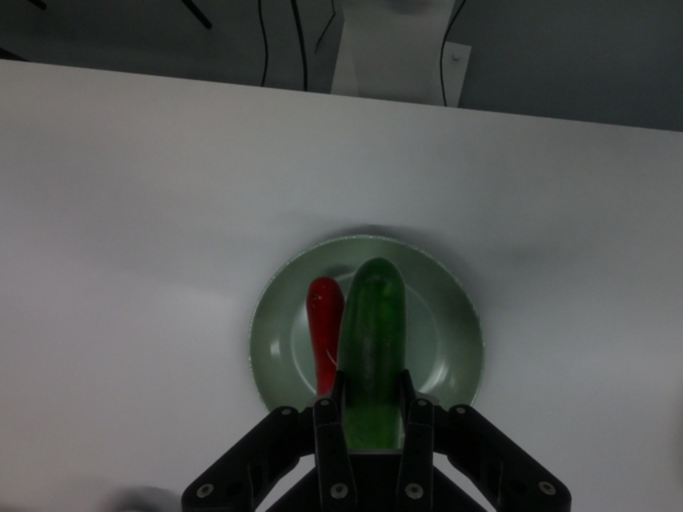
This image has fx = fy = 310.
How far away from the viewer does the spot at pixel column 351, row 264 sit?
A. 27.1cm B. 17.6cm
A.
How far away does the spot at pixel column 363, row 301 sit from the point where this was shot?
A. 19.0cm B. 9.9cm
A.
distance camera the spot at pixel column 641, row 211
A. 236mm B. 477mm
A.
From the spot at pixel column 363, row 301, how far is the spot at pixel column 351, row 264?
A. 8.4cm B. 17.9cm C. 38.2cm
A.
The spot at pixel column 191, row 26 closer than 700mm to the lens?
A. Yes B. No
B.
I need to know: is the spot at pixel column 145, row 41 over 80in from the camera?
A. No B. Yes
A.
